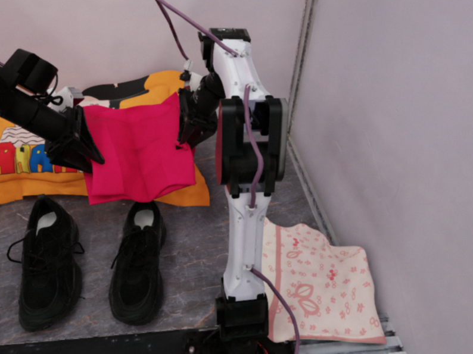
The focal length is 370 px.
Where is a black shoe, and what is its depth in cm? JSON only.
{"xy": [137, 290], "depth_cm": 69.7}
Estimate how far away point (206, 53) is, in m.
0.650
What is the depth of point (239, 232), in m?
0.544
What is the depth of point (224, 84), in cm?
57.7
